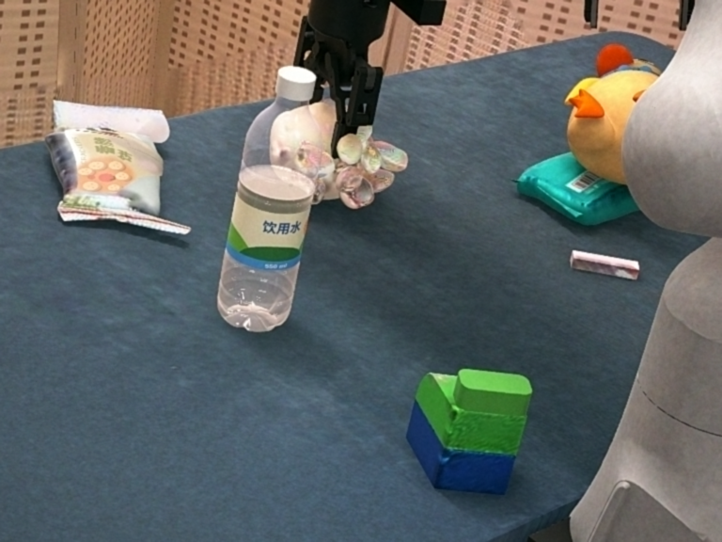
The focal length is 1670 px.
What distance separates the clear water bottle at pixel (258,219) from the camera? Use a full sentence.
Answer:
Seen from the camera, the clear water bottle at pixel (258,219) lies at a depth of 1.36 meters.
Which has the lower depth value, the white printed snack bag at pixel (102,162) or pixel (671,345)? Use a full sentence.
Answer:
Weighing the white printed snack bag at pixel (102,162) against pixel (671,345) for camera distance, the nearer is pixel (671,345).
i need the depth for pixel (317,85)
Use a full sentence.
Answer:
From the lens, pixel (317,85) is about 1.67 meters away.
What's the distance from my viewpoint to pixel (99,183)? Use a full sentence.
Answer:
From the lens, pixel (99,183) is about 1.55 meters away.
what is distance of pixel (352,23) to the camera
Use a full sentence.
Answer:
In this image, the depth of pixel (352,23) is roughly 1.57 meters.
